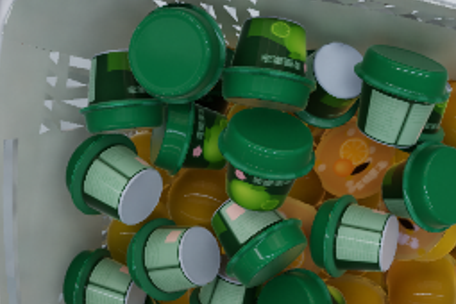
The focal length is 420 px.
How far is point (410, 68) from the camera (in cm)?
20.9
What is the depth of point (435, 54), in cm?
25.7
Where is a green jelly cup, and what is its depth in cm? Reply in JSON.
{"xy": [269, 160], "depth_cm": 22.5}
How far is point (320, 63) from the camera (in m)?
0.258
